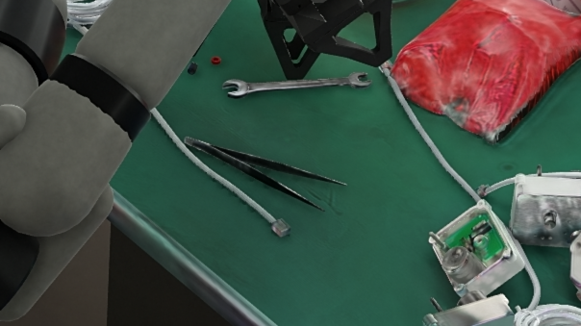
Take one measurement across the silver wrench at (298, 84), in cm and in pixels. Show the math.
True size ≈ 11.3 cm
Edges: (237, 89), (372, 80)
Apparent size = √((372 - 237)² + (89 - 80)²) = 135 px
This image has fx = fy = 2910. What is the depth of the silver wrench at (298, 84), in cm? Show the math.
Distance = focal length · true size / apparent size = 2910 · 11.3 / 135 = 243.6 cm
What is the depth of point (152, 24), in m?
1.740
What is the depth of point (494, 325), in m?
2.107
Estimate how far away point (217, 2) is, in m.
1.762
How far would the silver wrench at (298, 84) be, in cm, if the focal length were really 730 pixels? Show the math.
Distance = focal length · true size / apparent size = 730 · 11.3 / 135 = 61.1 cm
